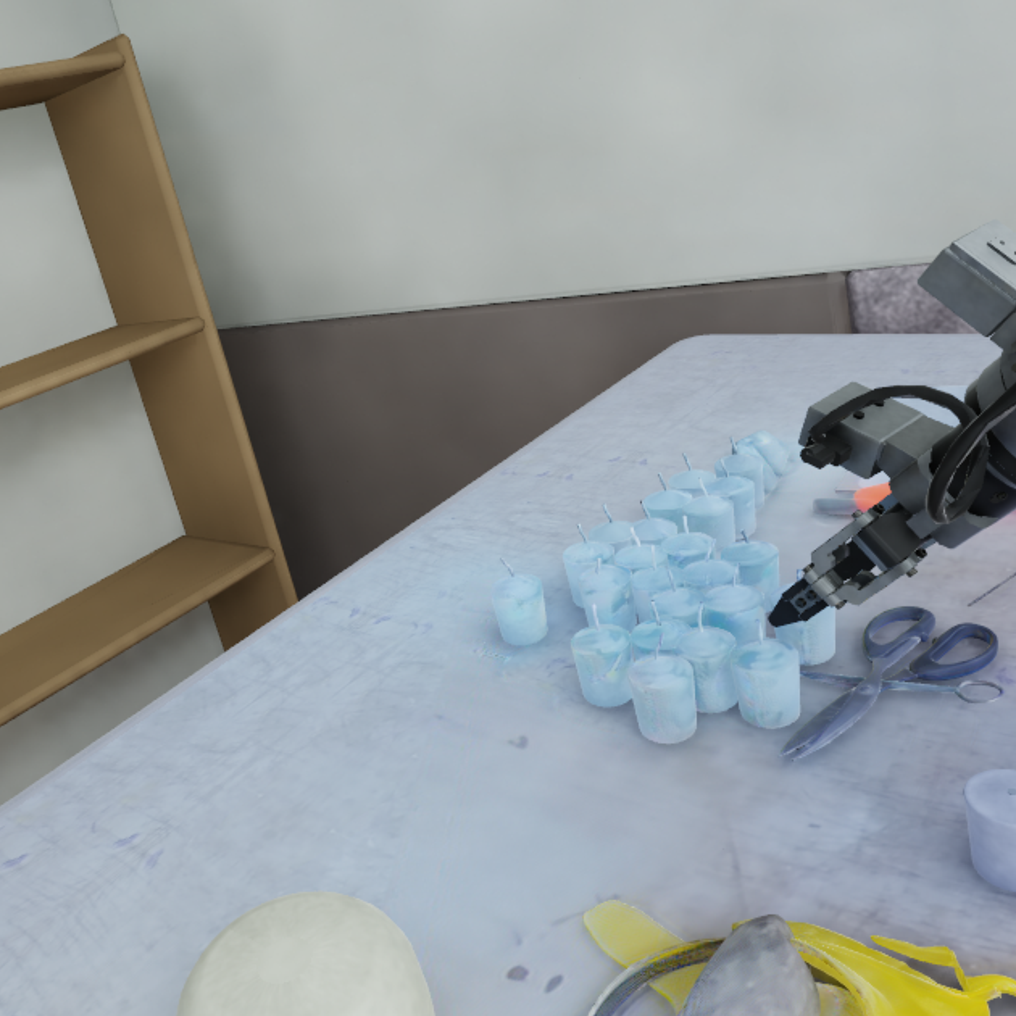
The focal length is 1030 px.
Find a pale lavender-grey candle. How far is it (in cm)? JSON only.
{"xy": [1000, 821], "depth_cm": 45.1}
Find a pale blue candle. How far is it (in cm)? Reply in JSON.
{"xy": [529, 621], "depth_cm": 73.6}
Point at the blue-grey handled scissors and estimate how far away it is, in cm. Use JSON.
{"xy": [853, 699], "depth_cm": 59.7}
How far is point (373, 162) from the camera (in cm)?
168.2
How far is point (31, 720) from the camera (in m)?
1.92
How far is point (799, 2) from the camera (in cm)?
116.7
